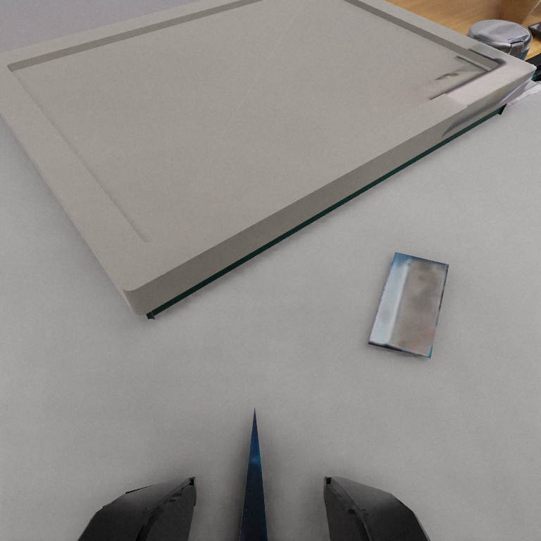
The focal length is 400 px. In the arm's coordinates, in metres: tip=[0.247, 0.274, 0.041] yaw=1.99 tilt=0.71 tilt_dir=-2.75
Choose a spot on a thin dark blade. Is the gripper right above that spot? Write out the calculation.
Thin dark blade: pixel (255, 499)
Spot straight below the gripper: (259, 494)
Offset right in the picture ≈ -0.001 m
Offset up in the picture ≈ -0.002 m
Picture right, in the arm's axes = (cos(yaw), sin(yaw)) = (cos(1.99), sin(1.99)) = (-0.407, 0.913)
Picture up, in the arm's axes = (-sin(yaw), cos(yaw)) = (-0.913, -0.407)
Move = offset right × picture right + offset up × picture up = -0.001 × (-0.407, 0.913) + (-0.002) × (-0.913, -0.407) = (0.002, 0.000) m
Goal = tip + move = (0.247, 0.274) + (0.002, 0.000) = (0.249, 0.274) m
Length of the move = √(0.002² + 0.000²) = 0.002 m
Lined up (within 0.02 m)? 0.002 < 0.02, so yes
